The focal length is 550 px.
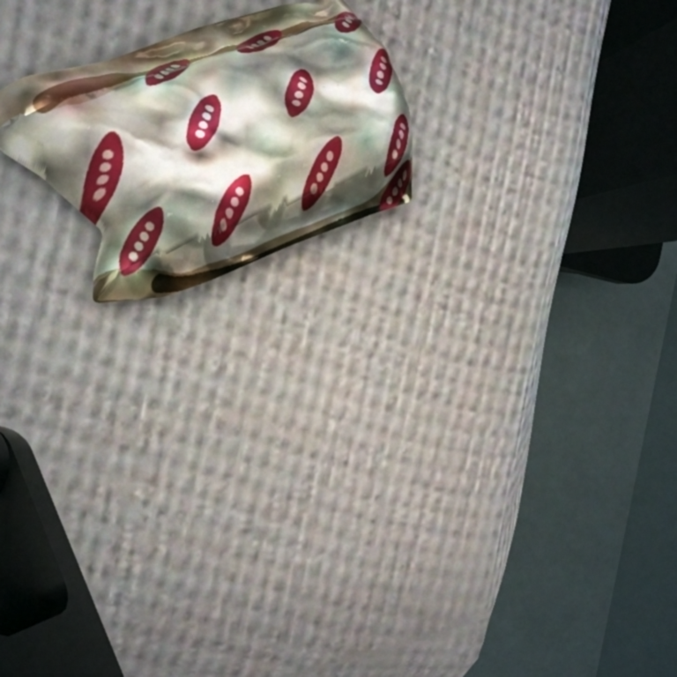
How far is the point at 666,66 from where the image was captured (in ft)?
1.471

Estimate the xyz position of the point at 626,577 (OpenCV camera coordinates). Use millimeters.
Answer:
(656, 545, 1250)

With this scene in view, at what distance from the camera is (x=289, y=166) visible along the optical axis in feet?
0.728

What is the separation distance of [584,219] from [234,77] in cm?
46.8

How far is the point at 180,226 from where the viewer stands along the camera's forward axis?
216 millimetres

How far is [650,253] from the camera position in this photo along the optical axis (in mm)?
1008

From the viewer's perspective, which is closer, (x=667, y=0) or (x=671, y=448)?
(x=667, y=0)

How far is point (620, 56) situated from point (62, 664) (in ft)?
2.008

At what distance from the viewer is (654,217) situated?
0.518m

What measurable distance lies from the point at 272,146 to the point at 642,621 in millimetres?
1476

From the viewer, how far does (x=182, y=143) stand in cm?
21.3

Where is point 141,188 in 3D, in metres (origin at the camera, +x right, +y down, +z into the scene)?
(-0.075, -0.058, 0.210)

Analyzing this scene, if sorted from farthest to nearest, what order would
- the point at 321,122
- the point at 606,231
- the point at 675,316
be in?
the point at 675,316, the point at 606,231, the point at 321,122

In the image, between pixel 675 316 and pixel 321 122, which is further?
pixel 675 316

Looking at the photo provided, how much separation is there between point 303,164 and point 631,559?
1.360 metres

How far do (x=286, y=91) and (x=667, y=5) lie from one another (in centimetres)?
109.1

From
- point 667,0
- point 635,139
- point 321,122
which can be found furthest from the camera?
point 667,0

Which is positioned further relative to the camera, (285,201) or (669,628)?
(669,628)

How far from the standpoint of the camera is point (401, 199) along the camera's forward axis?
10.05 inches

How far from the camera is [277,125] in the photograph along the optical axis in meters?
0.220

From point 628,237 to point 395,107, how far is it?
18.44 inches

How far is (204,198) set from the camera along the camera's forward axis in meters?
0.215

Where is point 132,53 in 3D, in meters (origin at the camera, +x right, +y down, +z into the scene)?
(-0.083, -0.115, 0.222)
